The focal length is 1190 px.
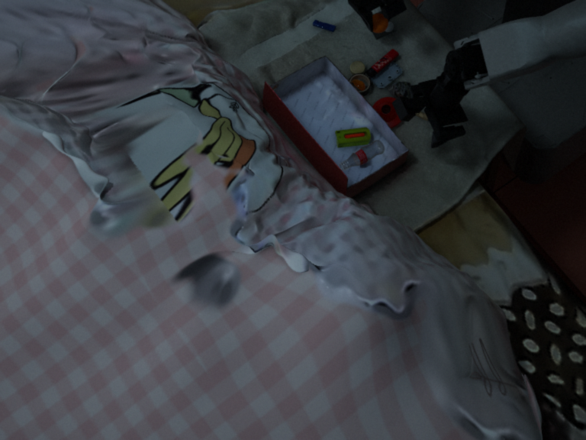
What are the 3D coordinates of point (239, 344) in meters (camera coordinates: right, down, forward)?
(-0.095, 0.220, 2.112)

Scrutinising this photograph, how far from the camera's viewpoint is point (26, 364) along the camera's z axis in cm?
216.9

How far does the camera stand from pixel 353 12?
2.62 metres

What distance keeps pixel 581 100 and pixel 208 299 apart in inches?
44.50

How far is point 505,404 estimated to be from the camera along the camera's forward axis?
2080 mm

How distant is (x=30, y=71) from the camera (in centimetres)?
242.9

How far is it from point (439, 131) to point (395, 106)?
0.10 meters

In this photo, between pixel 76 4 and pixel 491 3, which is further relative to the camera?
pixel 491 3

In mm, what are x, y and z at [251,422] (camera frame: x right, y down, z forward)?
(-72, 352, 2072)

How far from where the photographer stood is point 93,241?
2.19 metres

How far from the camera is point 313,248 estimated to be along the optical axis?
84.70 inches

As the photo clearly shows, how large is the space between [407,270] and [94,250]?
1.880ft

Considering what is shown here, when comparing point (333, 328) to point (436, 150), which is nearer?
point (333, 328)

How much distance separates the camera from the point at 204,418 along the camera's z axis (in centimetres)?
208.3

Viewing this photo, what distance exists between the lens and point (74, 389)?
2.15m

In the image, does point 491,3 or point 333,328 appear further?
point 491,3

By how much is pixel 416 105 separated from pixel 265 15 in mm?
499
